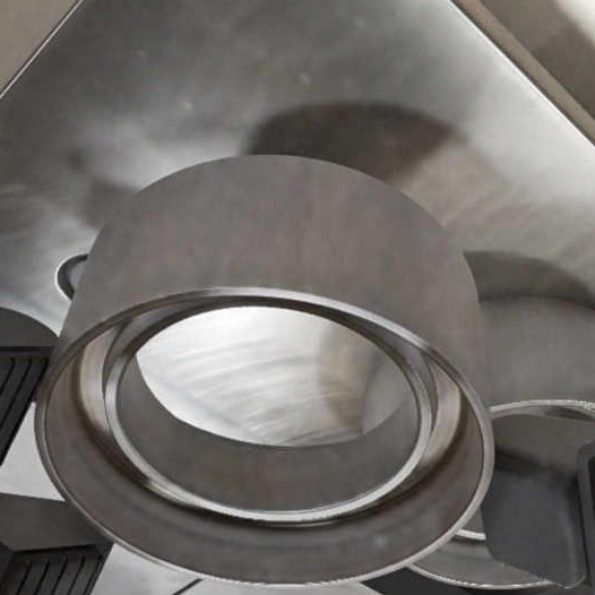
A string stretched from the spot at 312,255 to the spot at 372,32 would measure 6.4 cm.
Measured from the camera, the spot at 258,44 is 18.0 cm away.
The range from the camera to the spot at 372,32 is 17.9 cm.
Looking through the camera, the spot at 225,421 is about 24.9 cm away.
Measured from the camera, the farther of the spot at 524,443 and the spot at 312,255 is the spot at 524,443.
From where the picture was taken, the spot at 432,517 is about 16.2 cm away.
